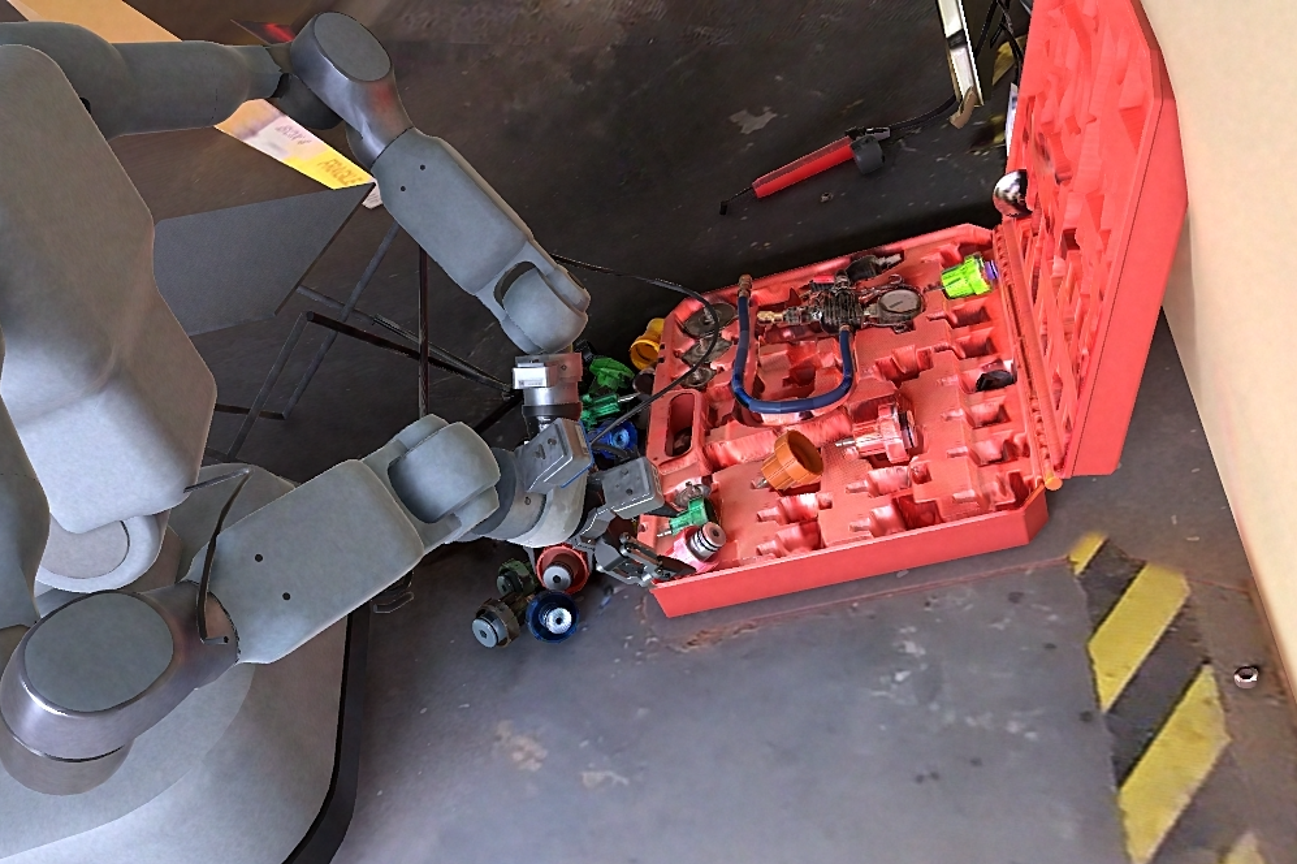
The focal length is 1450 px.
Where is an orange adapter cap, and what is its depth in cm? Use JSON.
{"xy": [788, 452], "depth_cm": 157.9}
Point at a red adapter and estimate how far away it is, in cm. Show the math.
Location: (890, 433)
Edge pixels: (859, 421), (918, 444)
Size in the image = sqrt((918 - 859)^2 + (444 - 421)^2) = 63 px
True size ≈ 6.9 cm
Distance = focal length * true size / size in the image = 1450 * 6.9 / 63 = 158.8 cm
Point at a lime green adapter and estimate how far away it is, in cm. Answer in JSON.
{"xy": [976, 272], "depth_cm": 175.5}
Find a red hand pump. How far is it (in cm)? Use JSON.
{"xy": [865, 152], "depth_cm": 211.4}
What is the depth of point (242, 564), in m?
1.011
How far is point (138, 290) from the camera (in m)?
1.306
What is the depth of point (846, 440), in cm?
161.6
